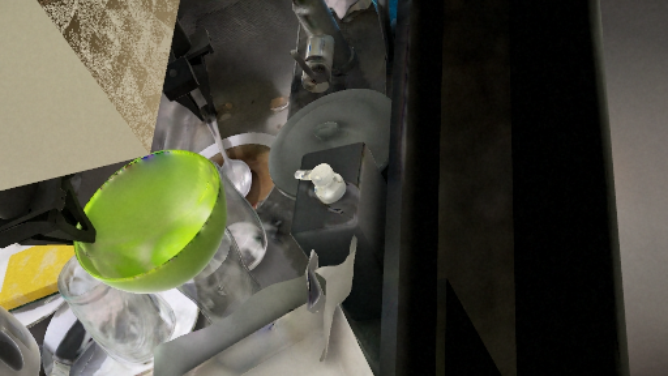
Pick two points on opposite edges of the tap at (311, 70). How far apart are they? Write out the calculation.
Actual size ≈ 6.6 cm
Opposite edges: (311, 35), (311, 91)
Size in pixels = 91 − 35 = 56 px
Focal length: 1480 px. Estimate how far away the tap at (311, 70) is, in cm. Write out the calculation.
Distance from the camera = focal length × actual size ÷ size in pixels = 1480 × 6.6 ÷ 56 = 174.4 cm
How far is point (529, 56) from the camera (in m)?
2.112
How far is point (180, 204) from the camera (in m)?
1.463
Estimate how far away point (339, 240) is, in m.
1.342
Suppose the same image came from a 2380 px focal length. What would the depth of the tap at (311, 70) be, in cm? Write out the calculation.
Distance from the camera = focal length × actual size ÷ size in pixels = 2380 × 6.6 ÷ 56 = 280.5 cm
